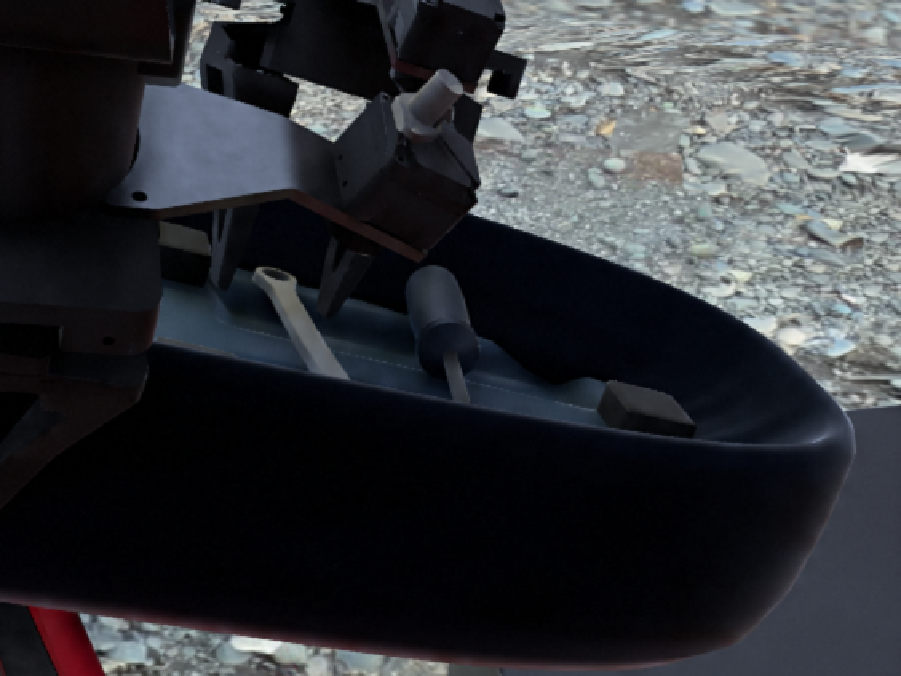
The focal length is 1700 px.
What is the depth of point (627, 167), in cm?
186.4
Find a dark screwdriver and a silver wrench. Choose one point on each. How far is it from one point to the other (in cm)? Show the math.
Dark screwdriver: at (444, 301), depth ≈ 59.1 cm
Silver wrench: at (301, 325), depth ≈ 57.1 cm
Difference in the image plane ≈ 5.0 cm
Depth difference = 59.1 − 57.1 = 2.0 cm
Total distance = √(difference in the image plane² + depth difference²) = √(5.0² + 2.0²) = 5.4 cm
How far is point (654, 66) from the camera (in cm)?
204.4
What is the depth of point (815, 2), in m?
2.186
